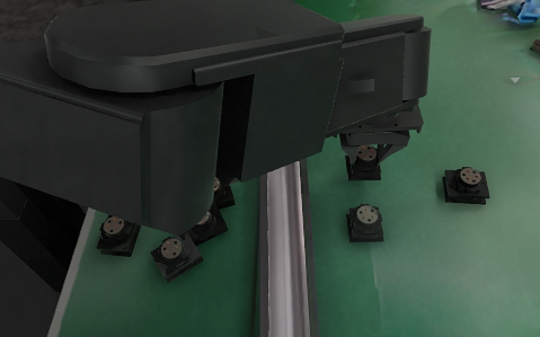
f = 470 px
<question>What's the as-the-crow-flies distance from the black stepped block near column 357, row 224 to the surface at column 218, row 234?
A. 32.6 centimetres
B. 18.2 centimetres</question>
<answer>B.</answer>
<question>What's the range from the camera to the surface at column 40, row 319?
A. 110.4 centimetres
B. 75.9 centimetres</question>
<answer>A.</answer>
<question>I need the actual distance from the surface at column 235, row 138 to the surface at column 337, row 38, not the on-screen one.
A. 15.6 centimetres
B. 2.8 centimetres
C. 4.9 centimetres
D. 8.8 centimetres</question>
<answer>D.</answer>
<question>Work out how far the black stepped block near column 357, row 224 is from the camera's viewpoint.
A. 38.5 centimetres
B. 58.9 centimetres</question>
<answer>B.</answer>
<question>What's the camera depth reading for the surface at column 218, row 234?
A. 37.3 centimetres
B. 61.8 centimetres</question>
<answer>B.</answer>
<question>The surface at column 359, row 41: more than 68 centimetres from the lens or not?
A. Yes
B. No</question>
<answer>B.</answer>
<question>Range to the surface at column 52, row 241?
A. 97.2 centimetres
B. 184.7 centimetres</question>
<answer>A.</answer>
